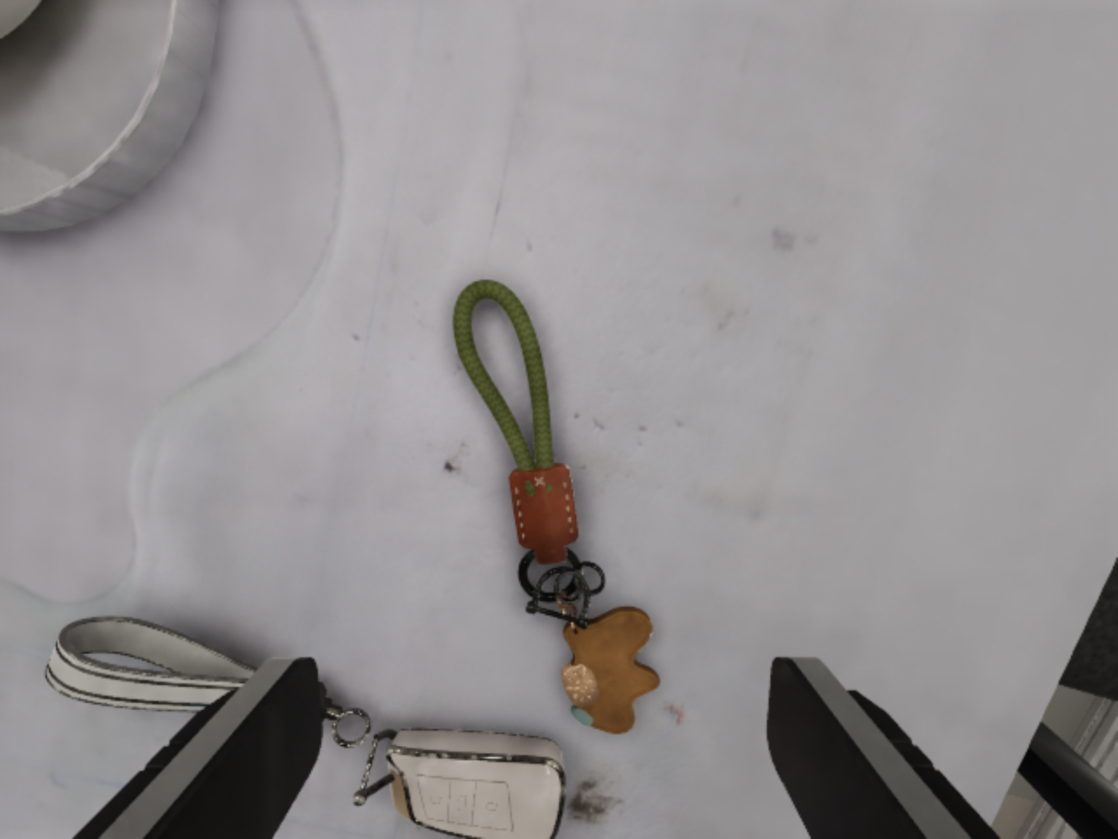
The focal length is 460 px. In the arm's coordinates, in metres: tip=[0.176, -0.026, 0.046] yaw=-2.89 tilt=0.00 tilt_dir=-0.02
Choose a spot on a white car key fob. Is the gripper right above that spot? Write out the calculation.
White car key fob: at (521, 778)
Spot straight below the gripper: (551, 533)
Error right in the picture ≈ -0.012 m
Error up in the picture ≈ -0.097 m
Picture right, in the arm's axes = (cos(yaw), sin(yaw)) = (cos(-2.89), sin(-2.89)) = (-0.969, -0.249)
Picture up, in the arm's axes = (-sin(yaw), cos(yaw)) = (0.249, -0.969)
Move = error right × picture right + error up × picture up = -0.012 × (-0.969, -0.249) + (-0.097) × (0.249, -0.969) = (-0.013, 0.097) m
Target = tip + move = (0.176, -0.026) + (-0.013, 0.097) = (0.163, 0.071) m
Length of the move = √((-0.013)² + 0.097²) = 0.098 m
Lined up (within 0.02 m)? 0.098 ≥ 0.02, so no
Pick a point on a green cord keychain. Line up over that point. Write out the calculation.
Green cord keychain: at (594, 694)
Spot straight below the gripper: (551, 533)
Error right in the picture ≈ 0.016 m
Error up in the picture ≈ -0.069 m
Picture right, in the arm's axes = (cos(yaw), sin(yaw)) = (cos(-2.89), sin(-2.89)) = (-0.969, -0.249)
Picture up, in the arm's axes = (-sin(yaw), cos(yaw)) = (0.249, -0.969)
Move = error right × picture right + error up × picture up = 0.016 × (-0.969, -0.249) + (-0.069) × (0.249, -0.969) = (-0.033, 0.063) m
Target = tip + move = (0.176, -0.026) + (-0.033, 0.063) = (0.143, 0.037) m
Length of the move = √((-0.033)² + 0.063²) = 0.071 m
Lined up to begin with (within 0.02 m)? 0.071 ≥ 0.02, so no
